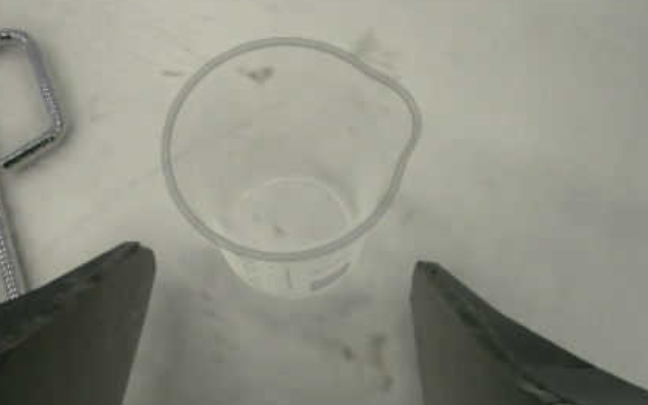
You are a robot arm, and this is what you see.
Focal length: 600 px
(1) Guess how far the clear beaker located at x=278, y=169 is from the lens.
Solution: 18.0 cm
(2) Is the surface at x=477, y=98 at less than 10 cm from the camera? Yes or no?
Solution: no
(3) i need the depth for the surface at x=5, y=112
Solution: 18.8 cm
(4) Report the depth value at the surface at x=19, y=270.
Solution: 16.8 cm
